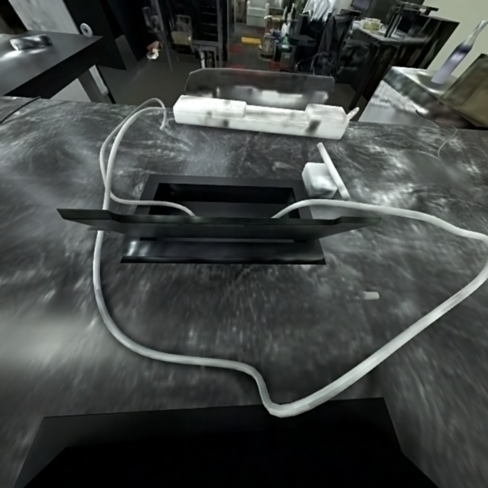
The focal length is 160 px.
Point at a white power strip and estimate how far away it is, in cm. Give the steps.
Position in the image: (277, 120)
Opposite edges: (173, 106), (348, 124)
Size in pixels = √((348 − 173)² + (124 − 106)²) = 176 px
Real size ≈ 30.3 cm
Depth = focal length × real size ÷ size in pixels = 160 × 30.3 ÷ 176 = 27.5 cm
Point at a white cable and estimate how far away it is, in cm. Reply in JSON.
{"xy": [165, 357], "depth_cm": 11.9}
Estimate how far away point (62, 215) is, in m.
0.09
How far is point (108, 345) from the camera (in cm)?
12.5
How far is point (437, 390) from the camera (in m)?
0.12
